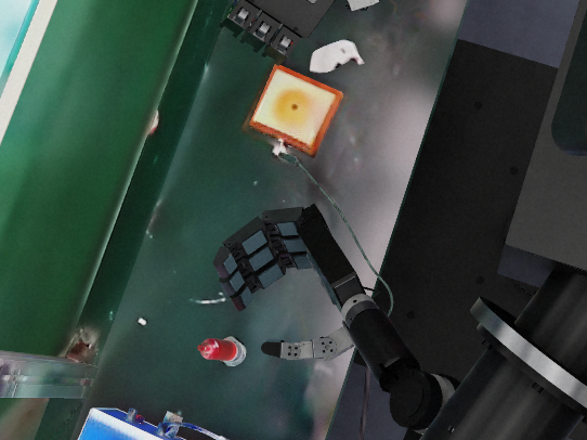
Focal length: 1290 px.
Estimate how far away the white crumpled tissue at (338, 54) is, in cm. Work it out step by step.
Physical span ≈ 6.8 cm
Edges: (309, 61), (357, 50)
Span in pixels = sqrt((357 - 309)^2 + (61 - 50)^2) = 49 px
Depth = focal length * physical span / span in pixels = 1290 * 6.8 / 49 = 179.0 cm
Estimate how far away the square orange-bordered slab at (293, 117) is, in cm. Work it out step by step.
Physical span ≈ 10.4 cm
Edges: (258, 102), (326, 132)
Span in pixels = sqrt((326 - 258)^2 + (132 - 102)^2) = 74 px
Depth = focal length * physical span / span in pixels = 1290 * 10.4 / 74 = 181.3 cm
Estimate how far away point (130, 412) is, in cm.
161.7
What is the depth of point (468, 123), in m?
2.14
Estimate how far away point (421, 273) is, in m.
2.09
